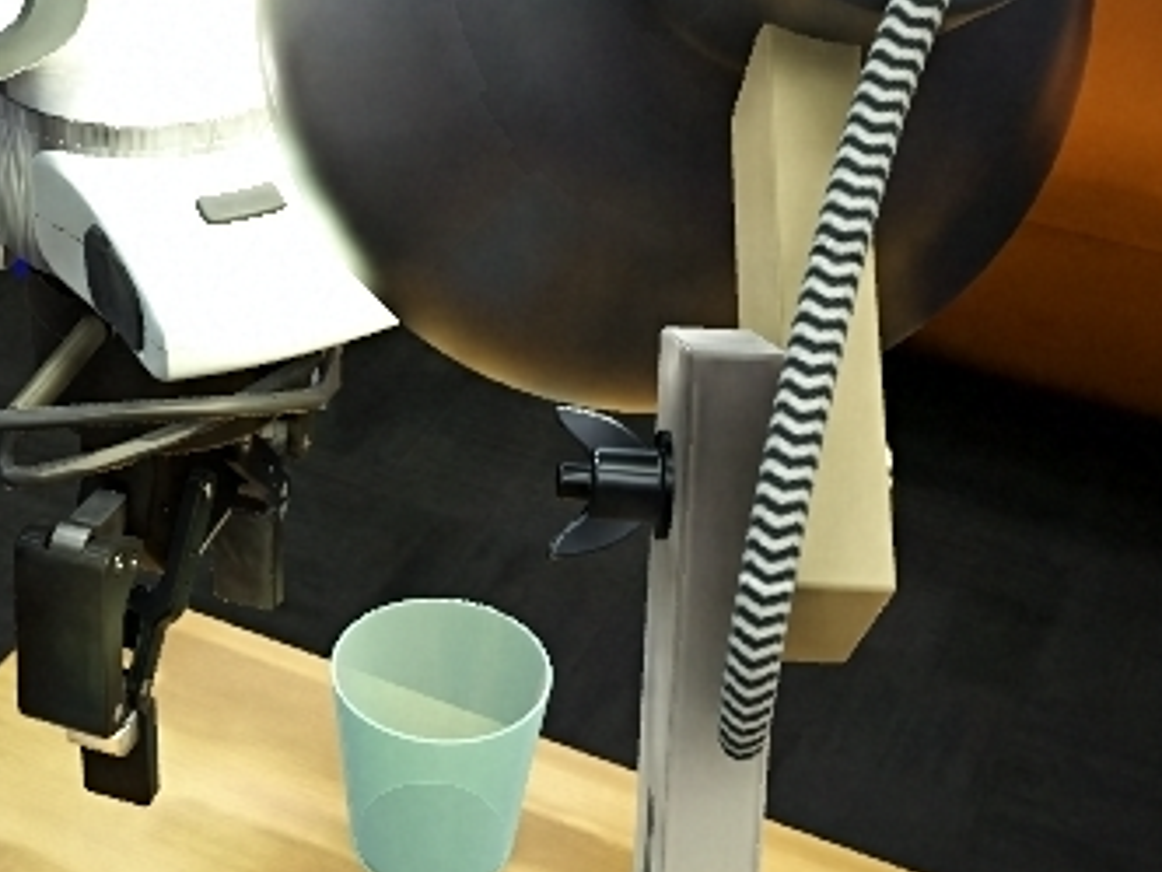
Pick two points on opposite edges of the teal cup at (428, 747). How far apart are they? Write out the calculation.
Real size ≈ 6.7 cm
Opposite edges: (339, 747), (534, 747)
Size in pixels = 534 - 339 = 195 px
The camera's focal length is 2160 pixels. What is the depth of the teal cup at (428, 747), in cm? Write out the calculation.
Distance from the camera = focal length · real size / size in pixels = 2160 · 6.7 / 195 = 74.2 cm
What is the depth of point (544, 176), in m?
0.334
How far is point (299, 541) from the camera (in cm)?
211.8
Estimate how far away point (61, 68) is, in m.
0.501
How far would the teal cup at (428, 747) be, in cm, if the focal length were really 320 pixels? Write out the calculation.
Distance from the camera = focal length · real size / size in pixels = 320 · 6.7 / 195 = 11.0 cm
